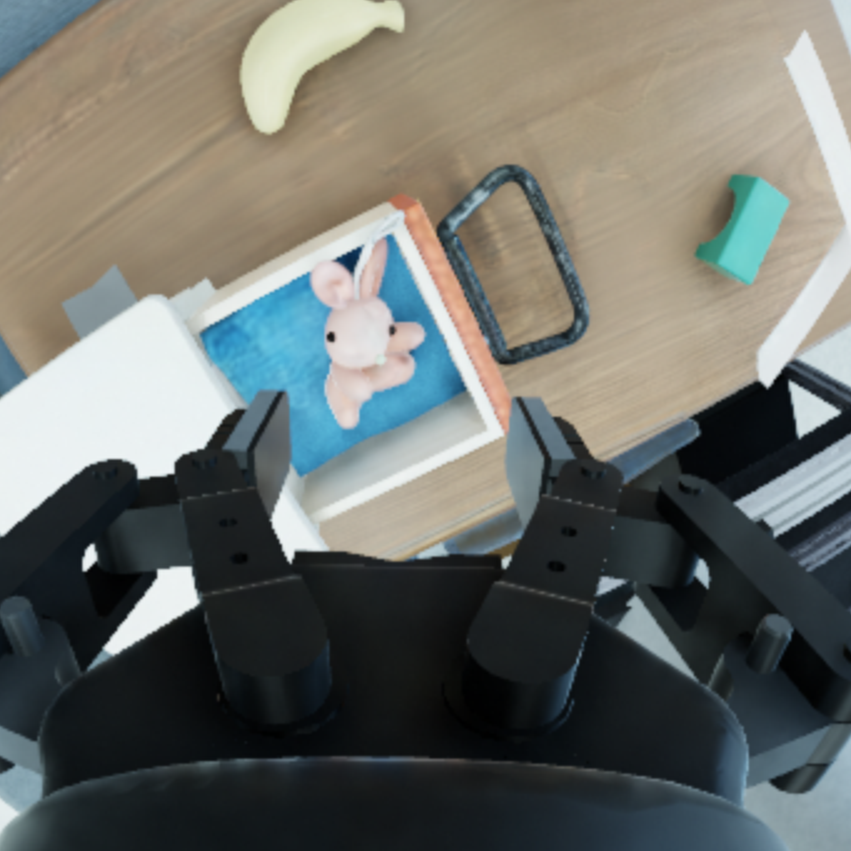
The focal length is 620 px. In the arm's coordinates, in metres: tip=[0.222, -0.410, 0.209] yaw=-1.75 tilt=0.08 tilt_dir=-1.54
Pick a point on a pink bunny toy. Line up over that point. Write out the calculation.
Pink bunny toy: pixel (368, 358)
Going straight down, the gripper lands at: (380, 322)
Offset right in the picture ≈ -0.006 m
Offset up in the picture ≈ -0.014 m
Picture right, in the arm's axes = (cos(yaw), sin(yaw)) = (cos(-1.75), sin(-1.75)) = (-0.178, -0.984)
Picture up, in the arm's axes = (-sin(yaw), cos(yaw)) = (0.984, -0.178)
Move = offset right × picture right + offset up × picture up = -0.006 × (-0.178, -0.984) + (-0.014) × (0.984, -0.178) = (-0.013, 0.008) m
Goal = tip + move = (0.222, -0.410) + (-0.013, 0.008) = (0.209, -0.402) m
Distance to move = √((-0.013)² + 0.008²) = 0.015 m
Lined up before moving (within 0.02 m)? 0.015 < 0.02, so yes
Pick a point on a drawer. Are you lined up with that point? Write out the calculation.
Drawer: pixel (457, 418)
Going straight down, the gripper lands at: (380, 322)
Offset right in the picture ≈ 0.040 m
Offset up in the picture ≈ -0.055 m
Picture right, in the arm's axes = (cos(yaw), sin(yaw)) = (cos(-1.75), sin(-1.75)) = (-0.178, -0.984)
Picture up, in the arm's axes = (-sin(yaw), cos(yaw)) = (0.984, -0.178)
Move = offset right × picture right + offset up × picture up = 0.040 × (-0.178, -0.984) + (-0.055) × (0.984, -0.178) = (-0.061, -0.030) m
Goal = tip + move = (0.222, -0.410) + (-0.061, -0.030) = (0.161, -0.440) m
Distance to move = √((-0.061)² + (-0.030)²) = 0.068 m
Lined up (within 0.02 m)? 0.068 ≥ 0.02, so no
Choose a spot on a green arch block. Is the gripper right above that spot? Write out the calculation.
Green arch block: pixel (749, 230)
Going straight down, the gripper lands at: (380, 322)
Offset right in the picture ≈ 0.213 m
Offset up in the picture ≈ 0.051 m
Picture right, in the arm's axes = (cos(yaw), sin(yaw)) = (cos(-1.75), sin(-1.75)) = (-0.178, -0.984)
Picture up, in the arm's axes = (-sin(yaw), cos(yaw)) = (0.984, -0.178)
Move = offset right × picture right + offset up × picture up = 0.213 × (-0.178, -0.984) + 0.051 × (0.984, -0.178) = (0.012, -0.219) m
Goal = tip + move = (0.222, -0.410) + (0.012, -0.219) = (0.234, -0.629) m
Distance to move = √(0.012² + (-0.219)²) = 0.219 m
Lined up (within 0.02 m)? 0.219 ≥ 0.02, so no
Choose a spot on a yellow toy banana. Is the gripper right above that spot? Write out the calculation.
Yellow toy banana: pixel (340, 16)
Going straight down, the gripper lands at: (380, 322)
Offset right in the picture ≈ -0.021 m
Offset up in the picture ≈ 0.144 m
Picture right, in the arm's axes = (cos(yaw), sin(yaw)) = (cos(-1.75), sin(-1.75)) = (-0.178, -0.984)
Picture up, in the arm's axes = (-sin(yaw), cos(yaw)) = (0.984, -0.178)
Move = offset right × picture right + offset up × picture up = -0.021 × (-0.178, -0.984) + 0.144 × (0.984, -0.178) = (0.145, -0.005) m
Goal = tip + move = (0.222, -0.410) + (0.145, -0.005) = (0.367, -0.415) m
Distance to move = √(0.145² + (-0.005)²) = 0.145 m
Lined up (within 0.02 m)? 0.145 ≥ 0.02, so no
